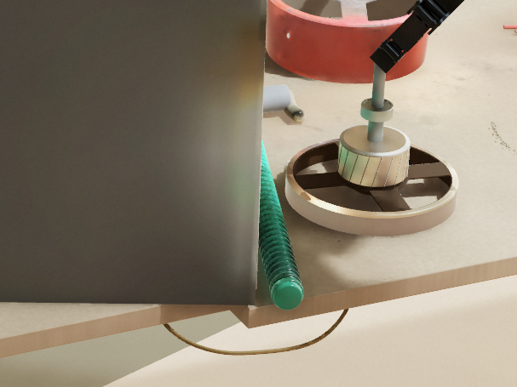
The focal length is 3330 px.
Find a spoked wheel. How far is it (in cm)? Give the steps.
Location: (369, 150)
Edges: (337, 138), (437, 225)
Apparent size = √((437 − 337)² + (225 − 138)²) = 133 px
Physical size ≈ 10.6 cm
Depth = focal length × physical size ÷ apparent size = 3330 × 10.6 ÷ 133 = 265.4 cm
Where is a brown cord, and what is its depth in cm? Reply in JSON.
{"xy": [278, 350], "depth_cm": 251.7}
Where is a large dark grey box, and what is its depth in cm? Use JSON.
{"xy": [123, 25], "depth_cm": 241.7}
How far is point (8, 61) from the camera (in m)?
2.424
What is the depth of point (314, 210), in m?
2.637
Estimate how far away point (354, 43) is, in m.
2.858
